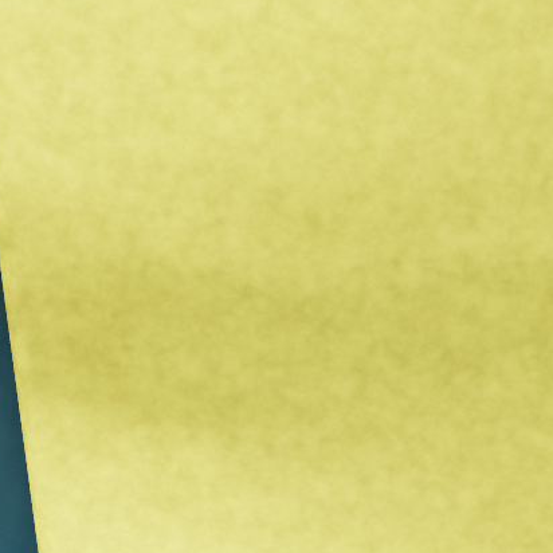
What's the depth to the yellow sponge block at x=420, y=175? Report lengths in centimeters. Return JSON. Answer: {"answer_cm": 17.7}
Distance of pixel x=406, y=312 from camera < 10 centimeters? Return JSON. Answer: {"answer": false}
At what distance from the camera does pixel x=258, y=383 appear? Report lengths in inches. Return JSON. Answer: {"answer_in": 7.4}
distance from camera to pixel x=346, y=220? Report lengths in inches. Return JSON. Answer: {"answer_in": 7.1}
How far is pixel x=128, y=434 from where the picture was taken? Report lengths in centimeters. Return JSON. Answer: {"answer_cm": 19.1}
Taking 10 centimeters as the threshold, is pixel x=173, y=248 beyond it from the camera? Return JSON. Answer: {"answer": true}
